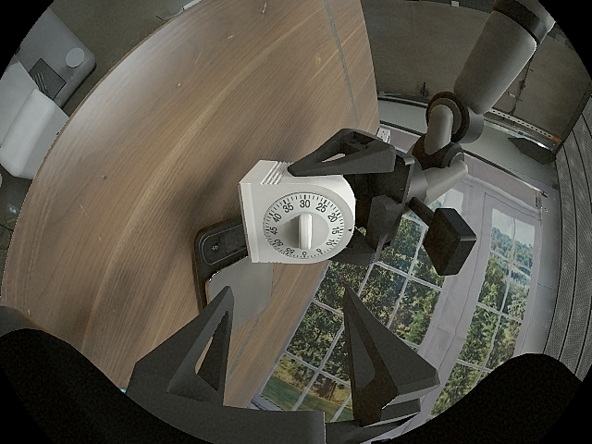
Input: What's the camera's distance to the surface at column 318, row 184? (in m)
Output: approximately 0.154 m
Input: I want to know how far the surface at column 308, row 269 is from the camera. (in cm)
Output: approximately 63.2 cm
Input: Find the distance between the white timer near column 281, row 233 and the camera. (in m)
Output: approximately 0.173 m
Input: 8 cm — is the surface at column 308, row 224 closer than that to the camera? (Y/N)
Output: N
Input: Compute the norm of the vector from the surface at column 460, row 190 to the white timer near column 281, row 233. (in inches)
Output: approximately 34.8 in
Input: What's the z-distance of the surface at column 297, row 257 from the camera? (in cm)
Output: approximately 19.2 cm
